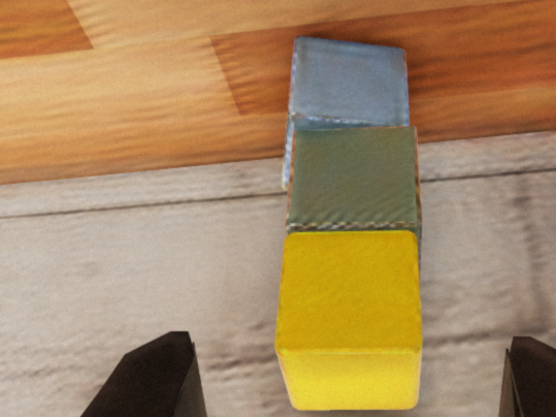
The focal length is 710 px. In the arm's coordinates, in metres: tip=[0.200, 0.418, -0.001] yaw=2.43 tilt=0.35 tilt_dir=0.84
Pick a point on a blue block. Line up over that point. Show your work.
Blue block: pixel (342, 99)
Spot straight below the gripper: (356, 32)
Gap right in the image: about -0.003 m
Gap up in the image: about -0.001 m
Image right, in the arm's axes = (cos(yaw), sin(yaw)) = (cos(2.43), sin(2.43)) = (-0.757, 0.653)
Image up, in the arm's axes = (-sin(yaw), cos(yaw)) = (-0.653, -0.757)
Move = gap right * image right + gap up * image up = -0.003 * (-0.757, 0.653) + (-0.001) * (-0.653, -0.757) = (0.003, -0.001) m
Goal = tip + move = (0.200, 0.418) + (0.003, -0.001) = (0.203, 0.417) m
Length of the move = sqrt(0.003^2 + (-0.001)^2) = 0.003 m
Lined up already (within 0.02 m)? 0.003 < 0.02, so yes
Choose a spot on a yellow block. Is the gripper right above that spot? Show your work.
Yellow block: pixel (363, 292)
Spot straight below the gripper: (356, 32)
Gap right in the image: about 0.003 m
Gap up in the image: about -0.004 m
Image right, in the arm's axes = (cos(yaw), sin(yaw)) = (cos(2.43), sin(2.43)) = (-0.757, 0.653)
Image up, in the arm's axes = (-sin(yaw), cos(yaw)) = (-0.653, -0.757)
Move = gap right * image right + gap up * image up = 0.003 * (-0.757, 0.653) + (-0.004) * (-0.653, -0.757) = (0.000, 0.005) m
Goal = tip + move = (0.200, 0.418) + (0.000, 0.005) = (0.200, 0.423) m
Length of the move = sqrt(0.000^2 + 0.005^2) = 0.005 m
Lined up (within 0.02 m)? 0.005 < 0.02, so yes
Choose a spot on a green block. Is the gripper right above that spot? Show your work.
Green block: pixel (325, 160)
Spot straight below the gripper: (356, 32)
Gap right in the image: about -0.007 m
Gap up in the image: about -0.003 m
Image right, in the arm's axes = (cos(yaw), sin(yaw)) = (cos(2.43), sin(2.43)) = (-0.757, 0.653)
Image up, in the arm's axes = (-sin(yaw), cos(yaw)) = (-0.653, -0.757)
Move = gap right * image right + gap up * image up = -0.007 * (-0.757, 0.653) + (-0.003) * (-0.653, -0.757) = (0.007, -0.002) m
Goal = tip + move = (0.200, 0.418) + (0.007, -0.002) = (0.207, 0.416) m
Length of the move = sqrt(0.007^2 + (-0.002)^2) = 0.007 m
Lined up (within 0.02 m)? 0.007 < 0.02, so yes
